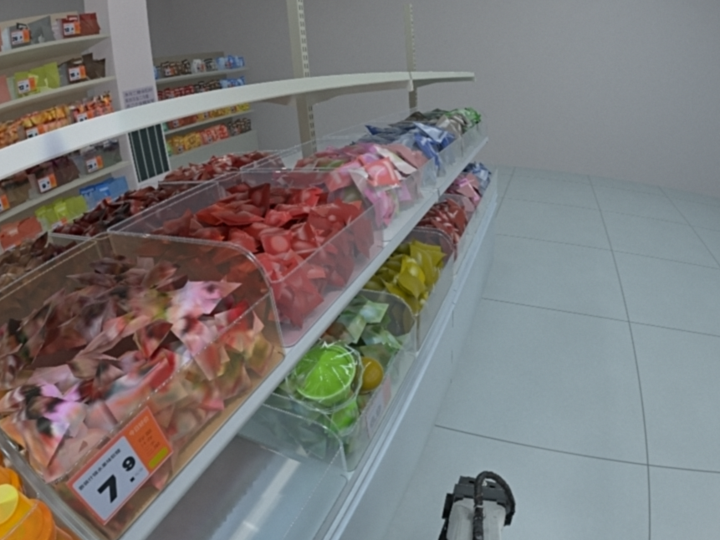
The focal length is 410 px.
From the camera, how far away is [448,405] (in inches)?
49.86

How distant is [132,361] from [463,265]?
1.089 meters

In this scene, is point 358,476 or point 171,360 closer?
point 171,360

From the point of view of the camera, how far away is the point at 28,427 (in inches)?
9.86

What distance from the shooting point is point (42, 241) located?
651 mm

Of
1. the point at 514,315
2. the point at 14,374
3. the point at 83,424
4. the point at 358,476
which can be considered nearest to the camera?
the point at 83,424

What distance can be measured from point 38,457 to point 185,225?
1.397 feet

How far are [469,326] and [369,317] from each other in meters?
0.944

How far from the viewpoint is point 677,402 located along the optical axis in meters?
1.090

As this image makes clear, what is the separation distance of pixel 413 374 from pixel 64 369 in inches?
27.63

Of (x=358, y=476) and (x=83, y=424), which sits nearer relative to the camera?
(x=83, y=424)

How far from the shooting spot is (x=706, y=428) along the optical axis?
0.958 metres

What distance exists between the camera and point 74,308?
425mm

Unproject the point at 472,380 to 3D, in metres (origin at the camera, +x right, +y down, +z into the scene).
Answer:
(0.392, 0.385, 1.357)

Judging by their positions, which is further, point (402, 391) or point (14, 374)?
point (402, 391)

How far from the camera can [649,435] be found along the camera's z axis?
1.005 meters

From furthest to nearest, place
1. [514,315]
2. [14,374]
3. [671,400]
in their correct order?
[514,315] → [671,400] → [14,374]

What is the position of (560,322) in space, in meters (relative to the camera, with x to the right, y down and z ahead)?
(0.862, 0.220, 1.604)

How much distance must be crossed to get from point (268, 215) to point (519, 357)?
45.47 inches

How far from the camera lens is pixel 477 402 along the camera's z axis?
49.65 inches

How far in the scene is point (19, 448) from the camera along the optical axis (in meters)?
0.288

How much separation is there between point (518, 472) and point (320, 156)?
3.273 ft

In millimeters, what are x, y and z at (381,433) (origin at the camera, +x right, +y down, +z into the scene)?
(40, 304, 721)
